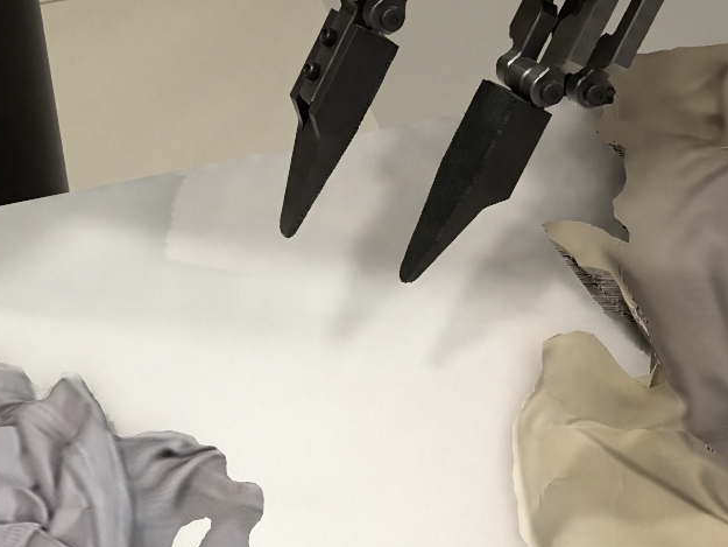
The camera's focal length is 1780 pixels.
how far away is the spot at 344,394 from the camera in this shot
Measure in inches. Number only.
23.0
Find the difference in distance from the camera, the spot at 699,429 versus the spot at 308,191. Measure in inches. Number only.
4.0
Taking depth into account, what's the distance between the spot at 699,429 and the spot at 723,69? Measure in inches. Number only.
5.8
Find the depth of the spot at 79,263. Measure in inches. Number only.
24.4
